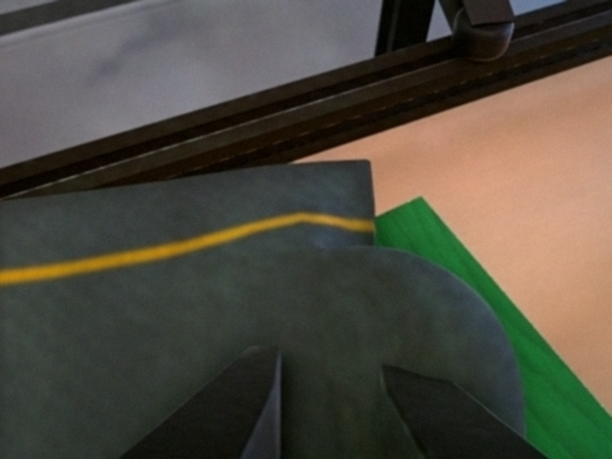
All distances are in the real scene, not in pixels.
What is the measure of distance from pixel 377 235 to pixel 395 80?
0.147m

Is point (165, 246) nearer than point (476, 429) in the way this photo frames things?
No

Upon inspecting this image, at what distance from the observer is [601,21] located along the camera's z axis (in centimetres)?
27.9

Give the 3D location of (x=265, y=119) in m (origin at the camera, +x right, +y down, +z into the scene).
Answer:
(-0.014, -0.037, 0.239)

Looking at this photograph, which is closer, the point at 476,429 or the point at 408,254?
the point at 476,429

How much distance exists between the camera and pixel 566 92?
282mm

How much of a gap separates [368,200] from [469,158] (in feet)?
0.509

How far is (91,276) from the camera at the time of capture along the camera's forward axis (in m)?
0.104

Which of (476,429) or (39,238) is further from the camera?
(39,238)

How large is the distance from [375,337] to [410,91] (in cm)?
18.3

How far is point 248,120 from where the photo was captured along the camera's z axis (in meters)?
0.246

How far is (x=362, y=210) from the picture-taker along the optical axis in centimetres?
11.1

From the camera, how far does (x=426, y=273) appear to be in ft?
0.279

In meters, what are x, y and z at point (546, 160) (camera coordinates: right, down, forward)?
(0.088, -0.025, 0.259)

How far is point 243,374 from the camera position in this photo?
0.255 feet

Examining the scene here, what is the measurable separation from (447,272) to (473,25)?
18.7cm

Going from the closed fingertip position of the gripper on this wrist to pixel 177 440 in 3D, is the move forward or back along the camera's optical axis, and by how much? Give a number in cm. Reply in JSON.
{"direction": "back", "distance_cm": 3.1}

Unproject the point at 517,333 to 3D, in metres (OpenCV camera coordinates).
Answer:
(0.032, 0.016, 0.108)

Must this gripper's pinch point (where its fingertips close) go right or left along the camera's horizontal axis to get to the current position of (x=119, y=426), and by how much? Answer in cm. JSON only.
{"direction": "left", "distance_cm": 2.5}

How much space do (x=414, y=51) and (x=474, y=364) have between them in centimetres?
20.6

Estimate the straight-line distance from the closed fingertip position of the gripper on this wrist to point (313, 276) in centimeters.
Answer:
1.3

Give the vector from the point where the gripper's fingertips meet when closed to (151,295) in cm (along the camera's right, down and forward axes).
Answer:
(-2.4, -0.9, 0.9)

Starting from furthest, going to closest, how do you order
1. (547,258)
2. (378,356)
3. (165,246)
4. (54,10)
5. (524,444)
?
(54,10)
(547,258)
(165,246)
(378,356)
(524,444)

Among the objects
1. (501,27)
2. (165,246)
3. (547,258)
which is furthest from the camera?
(501,27)

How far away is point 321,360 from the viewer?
0.289ft

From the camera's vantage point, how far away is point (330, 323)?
9.0cm

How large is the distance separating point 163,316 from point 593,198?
0.195 m
